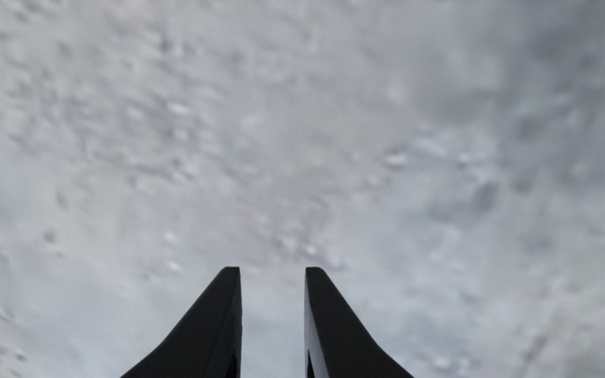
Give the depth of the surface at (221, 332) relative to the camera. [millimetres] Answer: Around 83 millimetres.
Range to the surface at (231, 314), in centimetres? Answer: The depth is 9 centimetres.
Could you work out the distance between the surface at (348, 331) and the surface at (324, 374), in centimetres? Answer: Straight line: 1 centimetre.
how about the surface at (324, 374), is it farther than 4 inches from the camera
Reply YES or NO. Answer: NO
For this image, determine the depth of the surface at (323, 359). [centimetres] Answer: Depth: 8 centimetres.
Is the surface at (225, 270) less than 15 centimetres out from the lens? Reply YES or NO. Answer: YES
